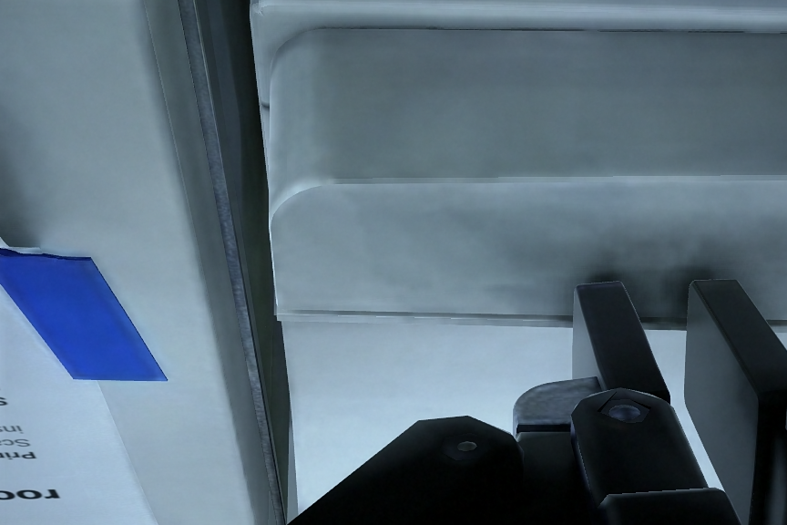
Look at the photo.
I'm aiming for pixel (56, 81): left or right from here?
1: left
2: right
1
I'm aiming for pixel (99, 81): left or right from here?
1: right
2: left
2
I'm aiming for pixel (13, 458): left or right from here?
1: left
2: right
1
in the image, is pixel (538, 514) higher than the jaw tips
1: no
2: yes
1
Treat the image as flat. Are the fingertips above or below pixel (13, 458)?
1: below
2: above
2
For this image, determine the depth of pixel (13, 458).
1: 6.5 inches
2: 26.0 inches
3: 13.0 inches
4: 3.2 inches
3
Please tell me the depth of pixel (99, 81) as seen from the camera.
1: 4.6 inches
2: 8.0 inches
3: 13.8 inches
2
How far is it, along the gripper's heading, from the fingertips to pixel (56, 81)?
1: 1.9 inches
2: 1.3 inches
1
